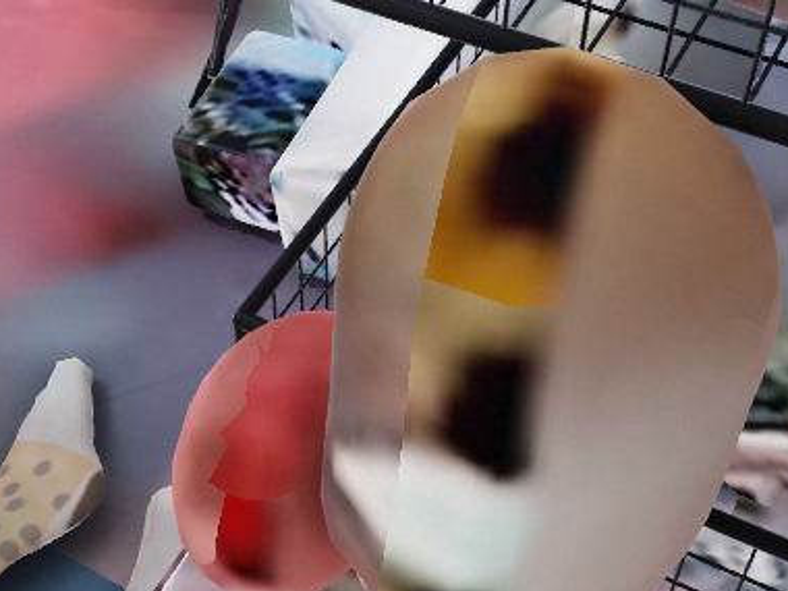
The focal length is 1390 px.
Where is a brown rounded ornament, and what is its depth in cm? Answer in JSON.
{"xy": [529, 202], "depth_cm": 17.0}
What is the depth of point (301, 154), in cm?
42.4
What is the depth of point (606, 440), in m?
0.180
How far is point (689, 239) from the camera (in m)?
0.172
